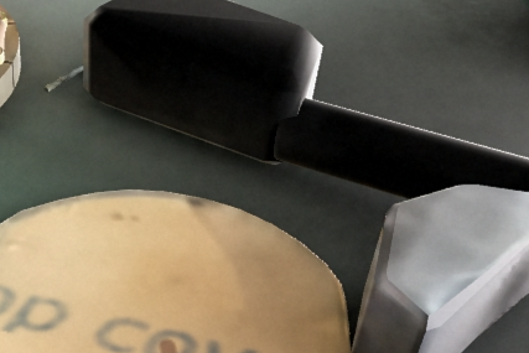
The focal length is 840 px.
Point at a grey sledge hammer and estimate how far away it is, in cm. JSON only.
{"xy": [470, 260], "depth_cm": 25.5}
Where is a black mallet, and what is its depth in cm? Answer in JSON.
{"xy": [176, 32], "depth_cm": 33.8}
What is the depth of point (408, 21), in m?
0.466
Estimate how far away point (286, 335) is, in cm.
27.7
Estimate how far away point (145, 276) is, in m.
0.292
